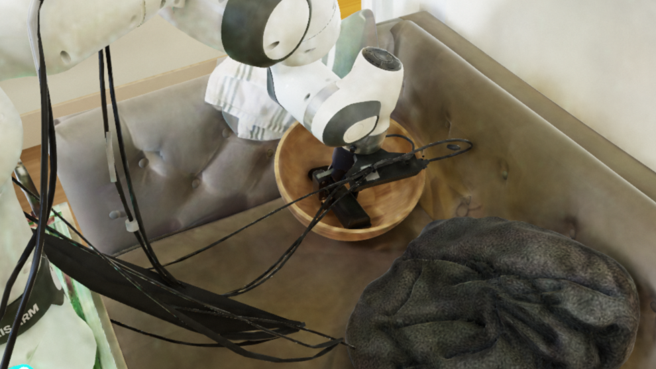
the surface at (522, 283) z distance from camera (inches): 37
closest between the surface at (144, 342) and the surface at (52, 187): surface at (52, 187)
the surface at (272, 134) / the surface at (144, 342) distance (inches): 17
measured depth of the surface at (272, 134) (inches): 50
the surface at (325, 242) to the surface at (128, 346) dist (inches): 16
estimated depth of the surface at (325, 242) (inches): 50
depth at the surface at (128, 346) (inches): 44
